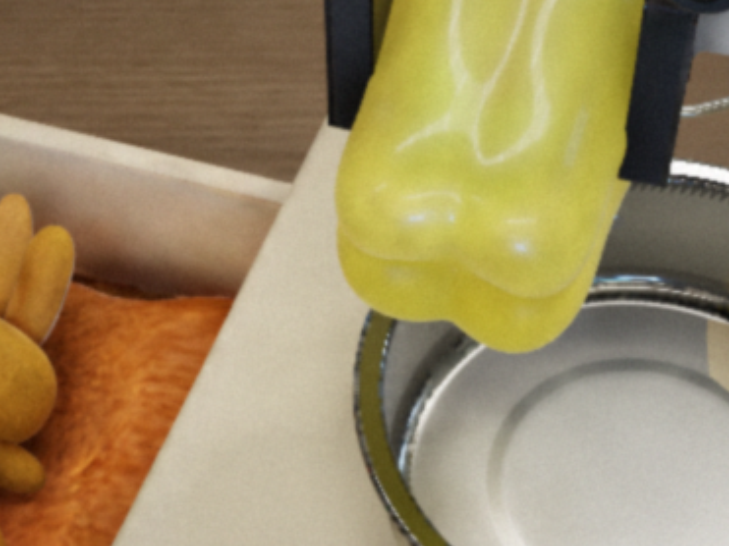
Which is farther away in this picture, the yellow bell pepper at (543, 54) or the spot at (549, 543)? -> the spot at (549, 543)
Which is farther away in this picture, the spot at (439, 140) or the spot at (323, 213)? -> the spot at (323, 213)
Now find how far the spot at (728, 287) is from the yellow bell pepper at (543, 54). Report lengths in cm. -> 10.2 cm
